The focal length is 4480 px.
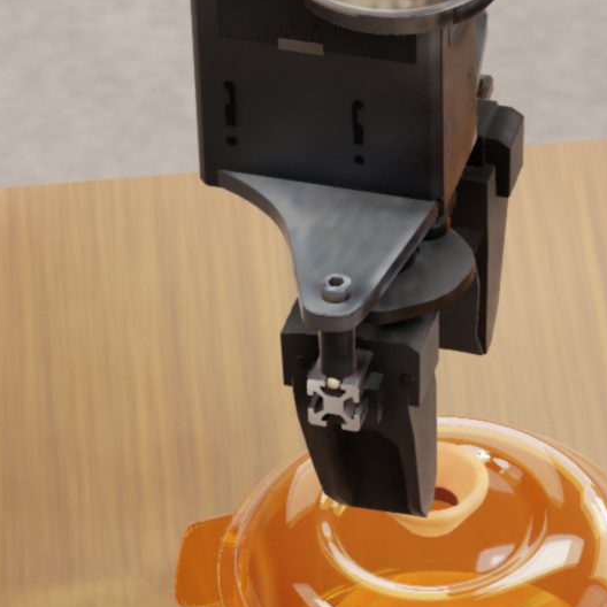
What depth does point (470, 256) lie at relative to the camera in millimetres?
833

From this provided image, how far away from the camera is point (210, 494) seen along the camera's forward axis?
0.99 metres

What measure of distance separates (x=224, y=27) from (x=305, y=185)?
36 mm

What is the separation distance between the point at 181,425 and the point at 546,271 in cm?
9.8

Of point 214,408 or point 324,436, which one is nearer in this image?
point 324,436

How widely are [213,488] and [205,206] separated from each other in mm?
101

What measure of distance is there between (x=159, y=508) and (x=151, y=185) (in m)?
0.12

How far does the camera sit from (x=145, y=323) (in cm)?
103.6

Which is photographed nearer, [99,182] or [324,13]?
[324,13]

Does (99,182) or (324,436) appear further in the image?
(99,182)

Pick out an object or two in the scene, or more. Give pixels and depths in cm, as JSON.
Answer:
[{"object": "clear orange cover", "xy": [543, 543], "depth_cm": 89.3}]

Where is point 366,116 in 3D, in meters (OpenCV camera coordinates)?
(0.012, -0.034, 0.825)

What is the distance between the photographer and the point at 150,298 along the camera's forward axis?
1.04m

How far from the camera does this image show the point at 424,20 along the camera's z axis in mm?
803

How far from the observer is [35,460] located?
1.00 meters

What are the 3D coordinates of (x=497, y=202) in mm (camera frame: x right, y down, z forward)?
(38, -20, 883)

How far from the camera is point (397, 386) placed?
830 mm

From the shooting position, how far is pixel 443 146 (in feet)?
2.71
